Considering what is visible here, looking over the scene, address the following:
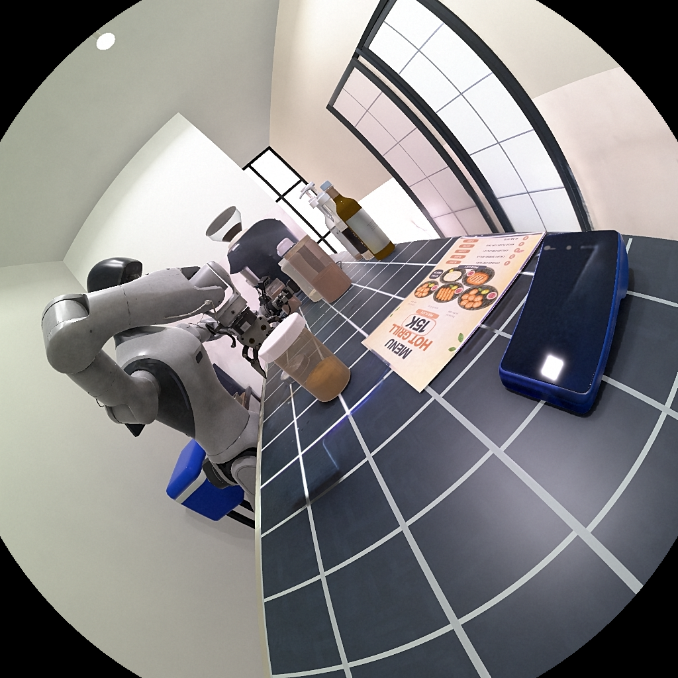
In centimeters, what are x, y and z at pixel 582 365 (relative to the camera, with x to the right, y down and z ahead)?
(17.4, 1.9, 13.8)

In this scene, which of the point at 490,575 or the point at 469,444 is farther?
the point at 469,444

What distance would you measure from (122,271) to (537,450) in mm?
914

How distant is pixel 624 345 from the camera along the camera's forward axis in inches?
5.16

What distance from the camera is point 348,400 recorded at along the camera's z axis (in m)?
0.391

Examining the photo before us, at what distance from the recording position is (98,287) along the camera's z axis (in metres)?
0.558

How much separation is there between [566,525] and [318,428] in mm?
343

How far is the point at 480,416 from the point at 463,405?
0.025 meters

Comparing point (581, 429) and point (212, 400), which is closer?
point (581, 429)

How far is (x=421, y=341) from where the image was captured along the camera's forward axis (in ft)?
1.182

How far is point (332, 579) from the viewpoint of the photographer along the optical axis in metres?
0.179

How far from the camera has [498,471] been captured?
16.3 centimetres

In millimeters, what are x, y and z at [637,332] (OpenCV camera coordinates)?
(245, -5, 124)

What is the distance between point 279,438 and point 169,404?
42.7 cm

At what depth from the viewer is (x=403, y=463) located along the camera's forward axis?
0.239 m

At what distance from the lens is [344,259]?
1282 millimetres

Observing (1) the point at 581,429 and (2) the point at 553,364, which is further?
(2) the point at 553,364
